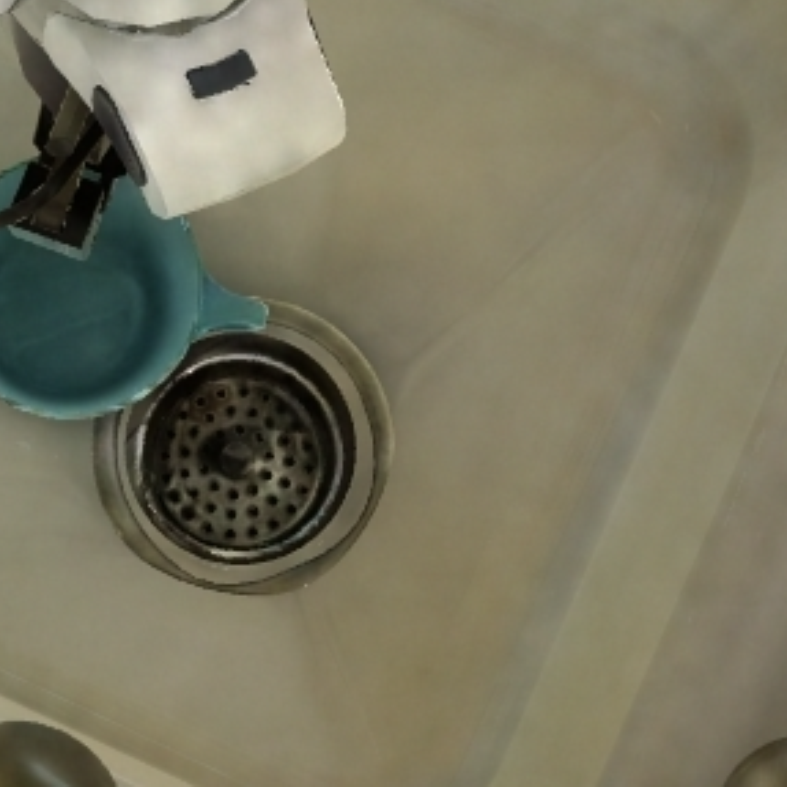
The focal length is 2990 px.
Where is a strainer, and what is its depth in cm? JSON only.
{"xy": [204, 445], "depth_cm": 119.6}
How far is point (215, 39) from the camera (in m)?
0.88
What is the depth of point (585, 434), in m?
1.14
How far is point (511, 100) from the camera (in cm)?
117.1
